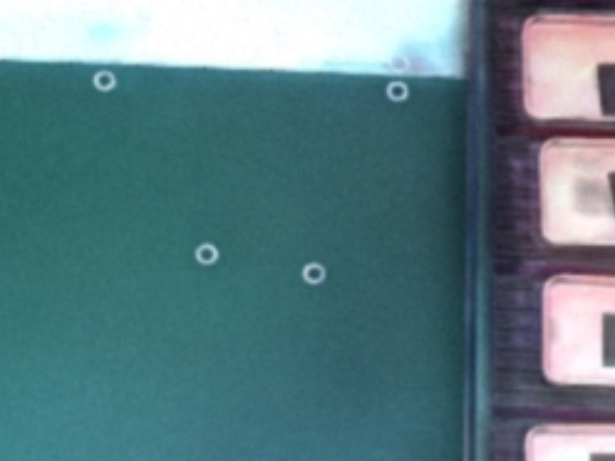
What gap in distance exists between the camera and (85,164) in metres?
1.905

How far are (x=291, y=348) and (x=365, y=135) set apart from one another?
9.2cm

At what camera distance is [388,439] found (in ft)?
6.136

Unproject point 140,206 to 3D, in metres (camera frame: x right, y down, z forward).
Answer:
(-0.063, -0.009, 1.900)

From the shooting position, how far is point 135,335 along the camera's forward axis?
1.879 m

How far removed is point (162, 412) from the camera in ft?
6.129

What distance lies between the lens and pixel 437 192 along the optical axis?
6.267 ft

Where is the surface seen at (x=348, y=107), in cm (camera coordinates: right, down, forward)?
(1.6, -4.7, 192.1)

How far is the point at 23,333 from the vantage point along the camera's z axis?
6.157 feet

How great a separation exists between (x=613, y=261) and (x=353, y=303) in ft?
0.325

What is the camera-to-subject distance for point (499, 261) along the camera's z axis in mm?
1886

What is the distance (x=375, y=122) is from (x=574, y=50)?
80 millimetres

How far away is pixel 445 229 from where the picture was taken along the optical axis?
190.5 cm

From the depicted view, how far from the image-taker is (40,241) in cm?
189.1

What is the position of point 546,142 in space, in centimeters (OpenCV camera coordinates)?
(9.0, -3.3, 190.3)
